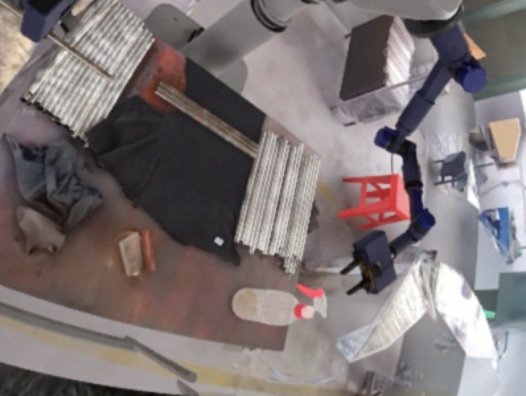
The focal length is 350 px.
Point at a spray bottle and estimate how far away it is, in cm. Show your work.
Pixel: (280, 311)
Edge pixels: (270, 324), (276, 290)
Size in the image = sqrt((276 - 270)**2 + (324 - 290)**2) = 35 px
Actual size ~ 8.3 cm
Distance = focal length * actual size / size in the image = 350 * 8.3 / 35 = 83.0 cm
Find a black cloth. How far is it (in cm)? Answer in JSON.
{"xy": [201, 187], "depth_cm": 87.8}
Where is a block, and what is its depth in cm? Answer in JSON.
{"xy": [127, 249], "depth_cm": 70.6}
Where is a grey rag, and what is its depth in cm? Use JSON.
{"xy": [36, 179], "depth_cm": 56.9}
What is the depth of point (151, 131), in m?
0.790
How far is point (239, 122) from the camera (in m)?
0.993
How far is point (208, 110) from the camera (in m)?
0.905
